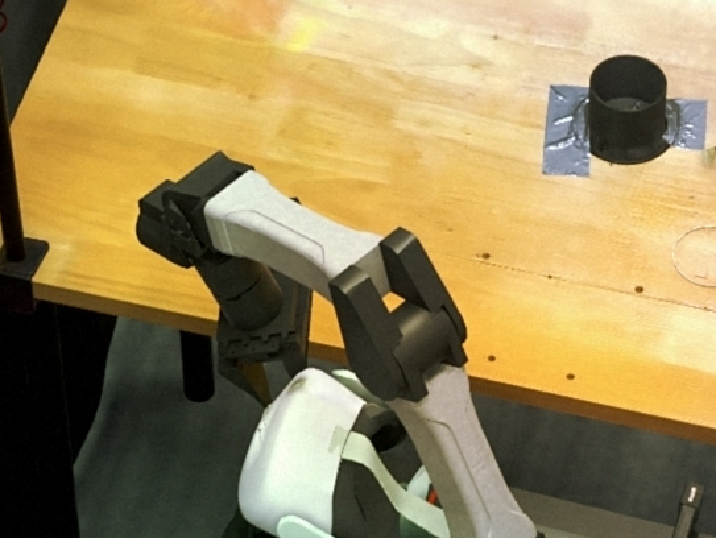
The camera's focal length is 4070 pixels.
- how far is the black cylindrical holder located at x=611, y=98 from the white vr headset located at x=323, y=447 in real life
A. 4 feet B. 1 foot C. 2 feet
- C. 2 feet
- how about the white vr headset located at x=323, y=447, is it farther than 20 feet from the camera
A. No B. Yes
- A. No
- In this picture, how far from the camera is the black cylindrical holder located at x=611, y=98?
A. 14 feet B. 8 feet
- A. 14 feet
- what is distance of pixel x=603, y=147 to the camera
A. 22 feet B. 5 feet C. 9 feet D. 14 feet
- D. 14 feet
- Estimate the depth separation of pixel x=572, y=0 relative to pixel x=369, y=323.
A. 4 feet B. 3 feet
- B. 3 feet
